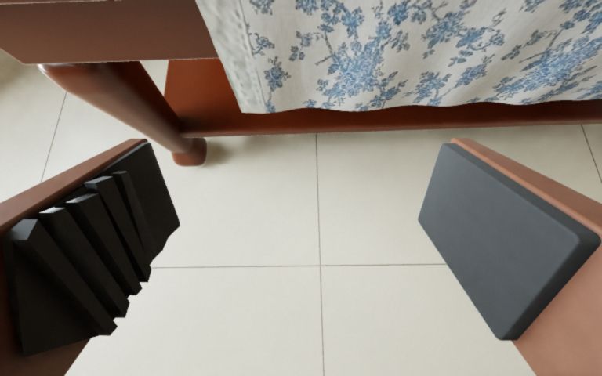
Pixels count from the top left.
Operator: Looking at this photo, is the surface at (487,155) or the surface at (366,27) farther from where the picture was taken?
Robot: the surface at (366,27)
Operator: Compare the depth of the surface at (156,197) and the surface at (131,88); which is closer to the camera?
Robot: the surface at (156,197)
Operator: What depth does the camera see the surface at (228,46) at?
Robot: 9.8 inches
